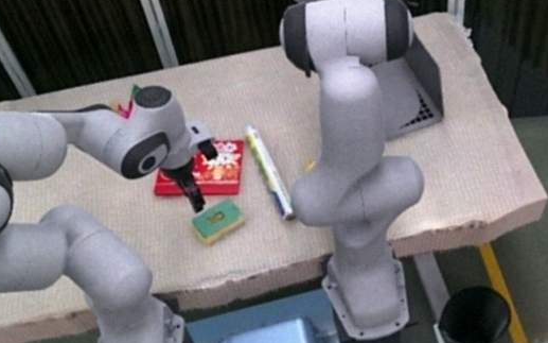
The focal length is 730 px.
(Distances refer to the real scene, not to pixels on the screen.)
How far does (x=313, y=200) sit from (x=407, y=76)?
79.2 cm

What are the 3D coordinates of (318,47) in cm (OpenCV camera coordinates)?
(7.2, -19.8, 116.8)

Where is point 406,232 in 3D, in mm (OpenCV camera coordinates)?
(314, 143, 1718)

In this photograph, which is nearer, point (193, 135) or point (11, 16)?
point (193, 135)

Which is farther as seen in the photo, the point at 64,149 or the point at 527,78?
the point at 527,78

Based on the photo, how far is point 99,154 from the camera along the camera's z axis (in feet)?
4.663

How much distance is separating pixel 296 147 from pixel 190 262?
0.409 metres

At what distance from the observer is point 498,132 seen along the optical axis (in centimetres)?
185.7

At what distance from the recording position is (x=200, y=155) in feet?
6.260

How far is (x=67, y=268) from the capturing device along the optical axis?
1340 mm

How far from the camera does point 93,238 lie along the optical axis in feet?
4.390

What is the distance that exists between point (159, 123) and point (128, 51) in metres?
1.069

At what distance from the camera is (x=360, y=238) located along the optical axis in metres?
1.440

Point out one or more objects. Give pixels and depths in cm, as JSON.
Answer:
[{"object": "black rounded shell", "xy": [474, 331], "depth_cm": 230.0}, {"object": "green-yellow sponge", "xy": [224, 225], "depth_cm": 175.8}]

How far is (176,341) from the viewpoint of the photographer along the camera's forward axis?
161.1 cm

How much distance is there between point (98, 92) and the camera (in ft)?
6.938

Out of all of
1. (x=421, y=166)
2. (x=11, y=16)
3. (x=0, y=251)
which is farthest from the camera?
(x=11, y=16)

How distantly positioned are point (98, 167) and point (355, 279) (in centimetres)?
78.7
